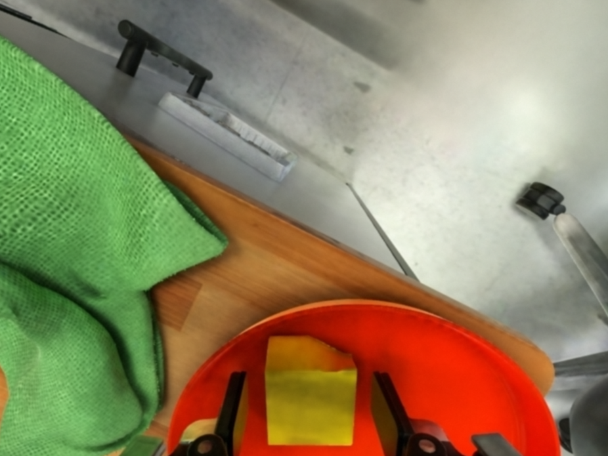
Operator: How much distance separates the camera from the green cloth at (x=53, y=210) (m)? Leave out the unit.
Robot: 0.125
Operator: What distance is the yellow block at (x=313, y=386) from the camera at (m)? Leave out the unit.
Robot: 0.144
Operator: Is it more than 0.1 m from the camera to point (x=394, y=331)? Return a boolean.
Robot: true
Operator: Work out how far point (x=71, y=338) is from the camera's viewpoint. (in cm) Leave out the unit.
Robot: 13.3
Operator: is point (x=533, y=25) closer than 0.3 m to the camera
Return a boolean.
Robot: false
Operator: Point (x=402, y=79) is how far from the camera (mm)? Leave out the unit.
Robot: 662
